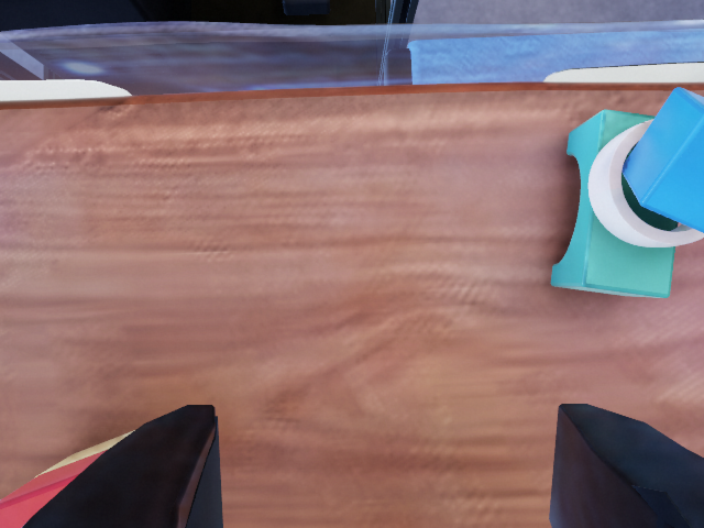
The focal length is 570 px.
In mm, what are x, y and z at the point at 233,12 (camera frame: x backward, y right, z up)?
(-748, -154, 328)

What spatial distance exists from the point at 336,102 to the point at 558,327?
0.403ft

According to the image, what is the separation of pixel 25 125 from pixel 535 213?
201mm

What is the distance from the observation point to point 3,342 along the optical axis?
0.721 feet

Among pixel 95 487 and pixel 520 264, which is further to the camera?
pixel 520 264

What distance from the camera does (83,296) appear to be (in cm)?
22.1

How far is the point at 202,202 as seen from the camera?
0.222 meters

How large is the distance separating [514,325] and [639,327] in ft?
0.160

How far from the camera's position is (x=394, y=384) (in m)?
0.221

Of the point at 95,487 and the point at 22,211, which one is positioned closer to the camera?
the point at 95,487

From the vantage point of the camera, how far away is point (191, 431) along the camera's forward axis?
8.3 cm

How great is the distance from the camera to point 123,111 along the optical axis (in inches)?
8.77

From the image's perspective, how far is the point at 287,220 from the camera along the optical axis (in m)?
0.222

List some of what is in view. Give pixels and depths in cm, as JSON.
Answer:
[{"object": "white ring", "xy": [601, 178], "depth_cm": 18.2}]

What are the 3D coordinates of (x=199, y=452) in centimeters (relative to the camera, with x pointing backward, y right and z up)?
(-7.7, -2.0, -2.5)

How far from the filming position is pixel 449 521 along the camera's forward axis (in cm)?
22.0

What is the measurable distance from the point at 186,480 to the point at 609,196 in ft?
0.507
